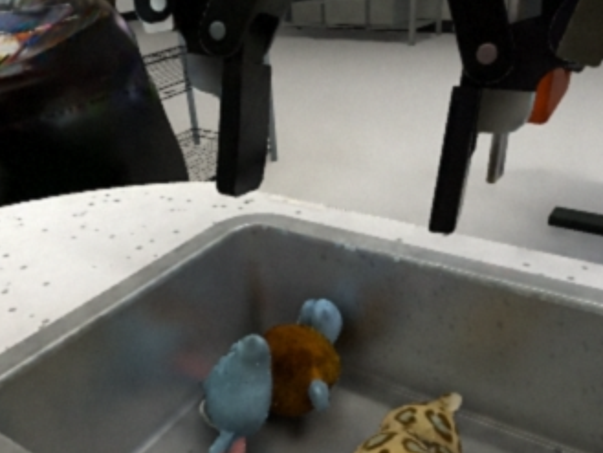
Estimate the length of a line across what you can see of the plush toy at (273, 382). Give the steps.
Real size ≈ 8.2 cm
Endpoints: (214, 441), (340, 317)
Apparent size = √((340 - 214)² + (441 - 317)²) = 177 px
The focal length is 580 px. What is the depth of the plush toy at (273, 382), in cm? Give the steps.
Depth = focal length × real size / apparent size = 580 × 8.2 / 177 = 26.9 cm
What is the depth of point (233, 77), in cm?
15.9
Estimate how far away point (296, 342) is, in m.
0.271
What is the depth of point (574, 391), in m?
0.238
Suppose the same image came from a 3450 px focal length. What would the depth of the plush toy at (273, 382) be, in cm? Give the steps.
Depth = focal length × real size / apparent size = 3450 × 8.2 / 177 = 159.8 cm
